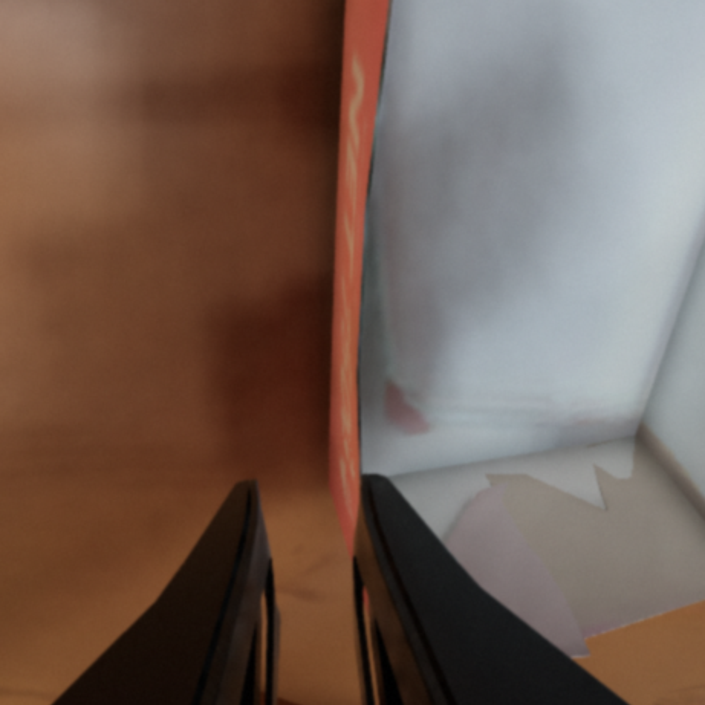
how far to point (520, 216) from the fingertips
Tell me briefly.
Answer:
The separation between the fingertips and point (520, 216) measures 10.4 cm.
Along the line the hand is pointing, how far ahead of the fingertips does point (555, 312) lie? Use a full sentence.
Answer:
To be level with point (555, 312), the gripper must still advance 8.7 cm.
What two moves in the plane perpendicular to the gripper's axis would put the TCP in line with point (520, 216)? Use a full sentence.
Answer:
It's 5.9 cm to the right and 2.0 cm up in the gripper's frame.
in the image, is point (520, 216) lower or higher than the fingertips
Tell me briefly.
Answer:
In the image, point (520, 216) appears higher than the fingertips.
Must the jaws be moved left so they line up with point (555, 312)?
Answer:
No
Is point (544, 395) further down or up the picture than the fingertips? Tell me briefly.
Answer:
In the picture, point (544, 395) appears further up.
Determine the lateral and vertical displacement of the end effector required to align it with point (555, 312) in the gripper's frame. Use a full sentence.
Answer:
It's 7.6 cm to the right and 1.1 cm down in the gripper's frame.
